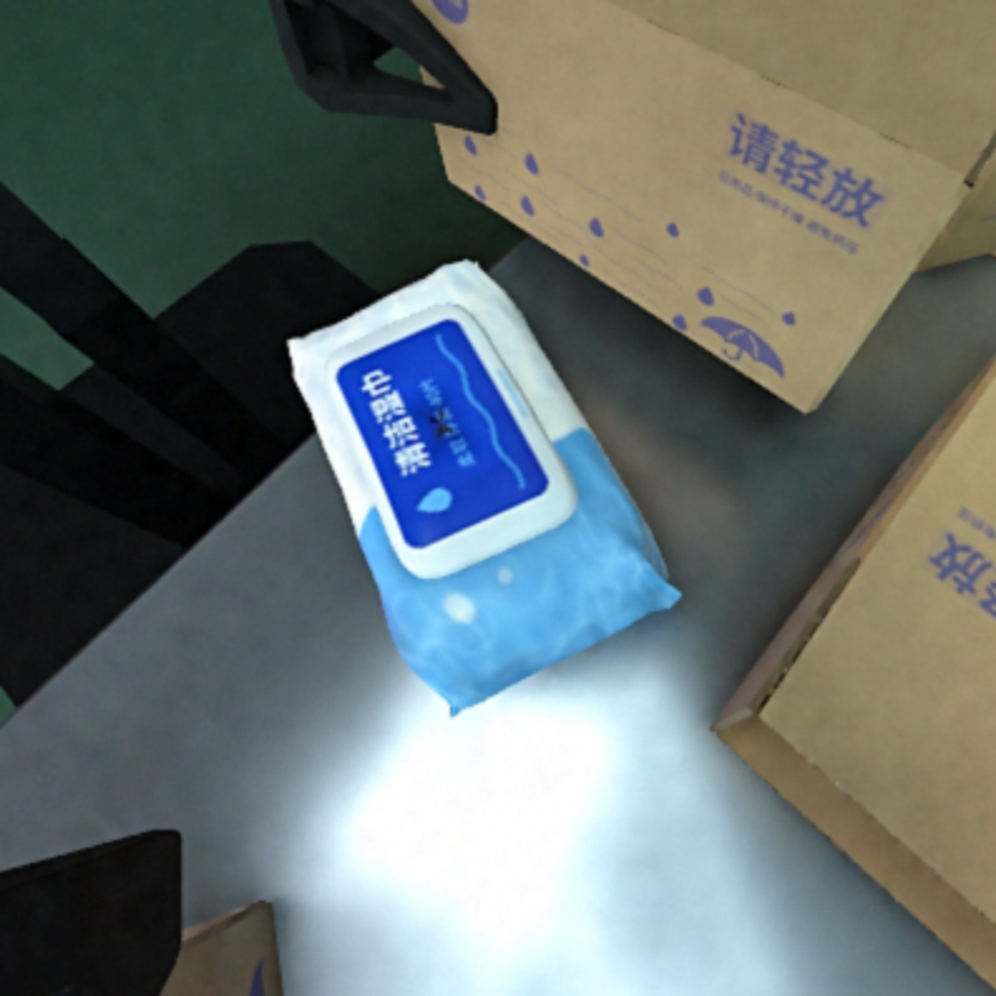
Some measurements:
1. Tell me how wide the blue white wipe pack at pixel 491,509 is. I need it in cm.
8.9 cm
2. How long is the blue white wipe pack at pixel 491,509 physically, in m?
Roughly 0.150 m at its longest.
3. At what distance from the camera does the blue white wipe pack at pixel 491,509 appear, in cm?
Looks like 20.8 cm.
